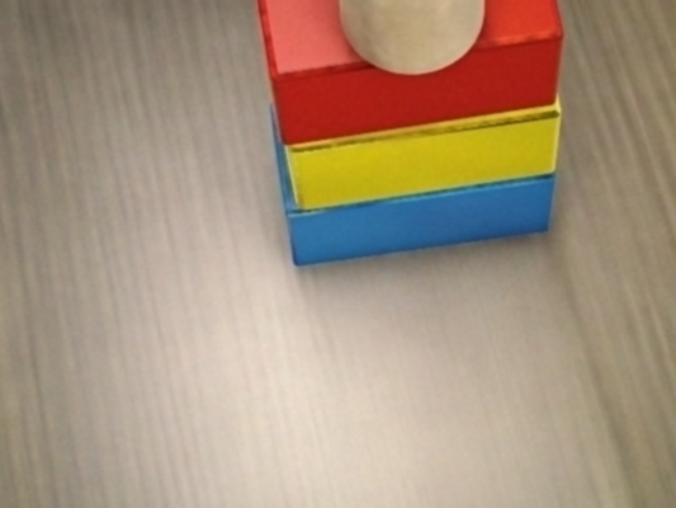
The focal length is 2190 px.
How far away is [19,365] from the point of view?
0.512 meters

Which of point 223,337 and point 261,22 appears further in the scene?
point 223,337

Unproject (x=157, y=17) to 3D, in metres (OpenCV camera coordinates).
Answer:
(-0.045, -0.059, 0.549)

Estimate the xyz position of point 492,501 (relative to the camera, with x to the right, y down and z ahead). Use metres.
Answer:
(0.035, 0.056, 0.495)

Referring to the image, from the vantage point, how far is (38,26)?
55.0 cm

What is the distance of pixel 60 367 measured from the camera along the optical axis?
512 mm

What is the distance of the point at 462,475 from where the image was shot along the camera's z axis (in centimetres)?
49.8

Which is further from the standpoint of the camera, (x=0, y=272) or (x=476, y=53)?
(x=0, y=272)

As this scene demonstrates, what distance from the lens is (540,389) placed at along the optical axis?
505 millimetres

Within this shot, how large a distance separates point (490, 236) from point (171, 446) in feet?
0.295

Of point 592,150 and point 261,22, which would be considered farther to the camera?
point 592,150

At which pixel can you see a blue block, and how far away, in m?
(310, 243), 0.508 m

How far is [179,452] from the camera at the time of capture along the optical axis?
19.77 inches

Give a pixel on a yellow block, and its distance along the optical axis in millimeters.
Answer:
(513, 144), 477 millimeters

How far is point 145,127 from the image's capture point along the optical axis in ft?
1.761

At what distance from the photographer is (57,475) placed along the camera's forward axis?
19.73 inches

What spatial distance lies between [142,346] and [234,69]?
0.250 feet

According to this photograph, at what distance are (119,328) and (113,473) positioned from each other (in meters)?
0.036

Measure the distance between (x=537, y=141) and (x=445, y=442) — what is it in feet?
0.243
